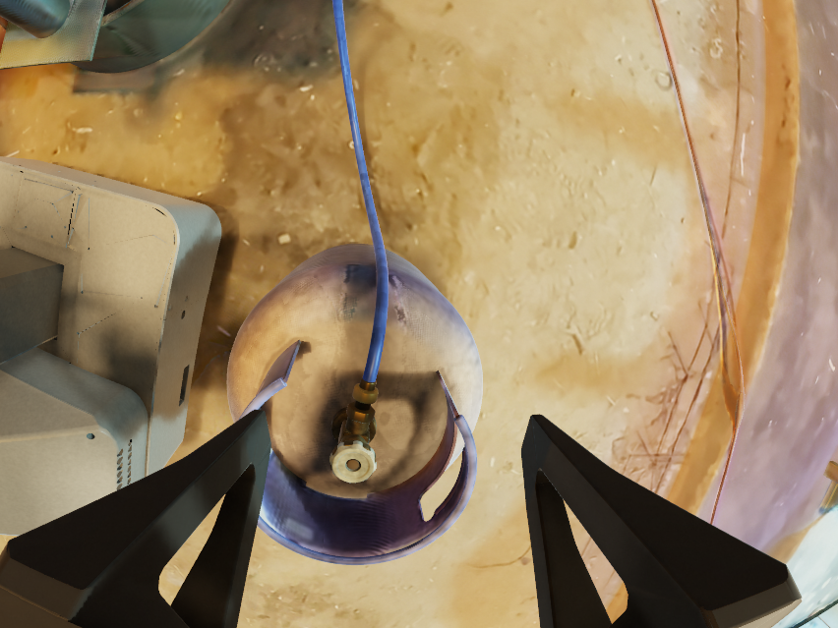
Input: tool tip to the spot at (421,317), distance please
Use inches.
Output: 13.1 inches
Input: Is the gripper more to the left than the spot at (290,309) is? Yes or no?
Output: no
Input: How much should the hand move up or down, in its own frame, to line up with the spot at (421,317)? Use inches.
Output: 5.5 inches down
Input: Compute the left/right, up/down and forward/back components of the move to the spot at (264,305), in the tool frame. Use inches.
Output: 5.8 inches to the left, then 5.3 inches down, then 12.4 inches forward
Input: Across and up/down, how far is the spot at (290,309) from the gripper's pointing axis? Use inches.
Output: 4.4 inches to the left, then 5.0 inches down
